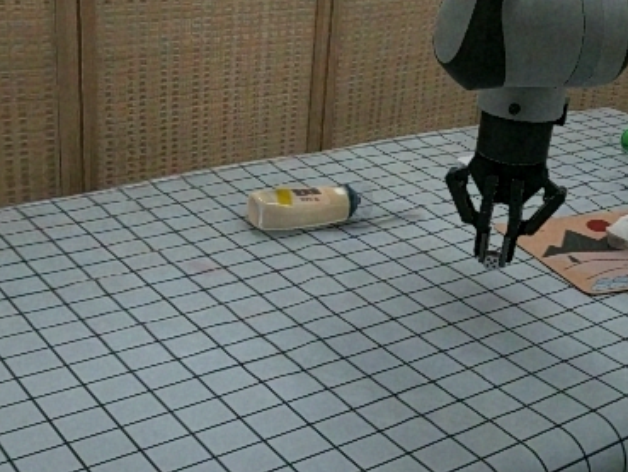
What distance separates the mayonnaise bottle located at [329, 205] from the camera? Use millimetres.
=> Roughly 1252 millimetres
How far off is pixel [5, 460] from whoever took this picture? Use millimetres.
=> Roughly 789 millimetres
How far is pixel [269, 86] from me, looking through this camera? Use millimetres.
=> Roughly 1786 millimetres
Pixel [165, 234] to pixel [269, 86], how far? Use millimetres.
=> Roughly 635 millimetres
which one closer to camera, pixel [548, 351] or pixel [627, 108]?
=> Pixel [548, 351]
